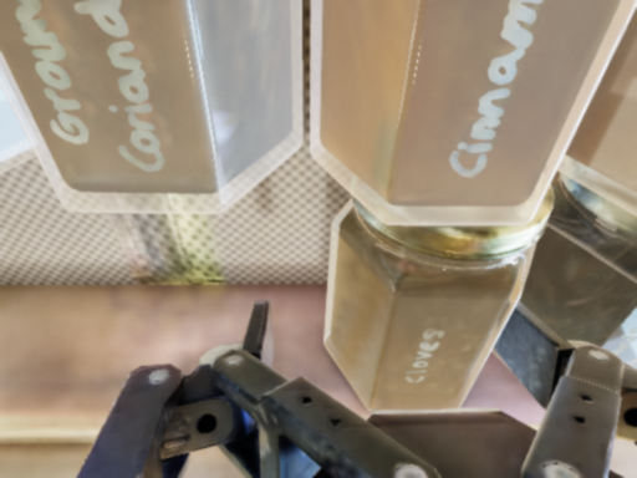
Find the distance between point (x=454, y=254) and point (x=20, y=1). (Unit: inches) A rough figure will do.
~4 in.
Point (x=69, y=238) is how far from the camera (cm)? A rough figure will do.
~20 cm.
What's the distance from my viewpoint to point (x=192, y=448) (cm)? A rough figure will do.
~11 cm.
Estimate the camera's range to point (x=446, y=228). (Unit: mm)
~113 mm.
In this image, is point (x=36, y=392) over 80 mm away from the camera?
Yep.
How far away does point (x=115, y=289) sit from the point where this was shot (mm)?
~224 mm.
